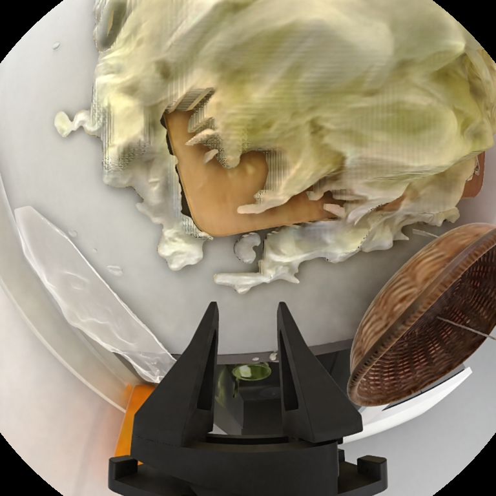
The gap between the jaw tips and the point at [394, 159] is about 0.10 meters.
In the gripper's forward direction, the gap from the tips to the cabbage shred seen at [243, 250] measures 0.04 meters.
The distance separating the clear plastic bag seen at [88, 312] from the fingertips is 0.16 meters.
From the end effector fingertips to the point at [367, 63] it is 0.13 meters.
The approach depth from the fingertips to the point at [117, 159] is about 0.03 meters.
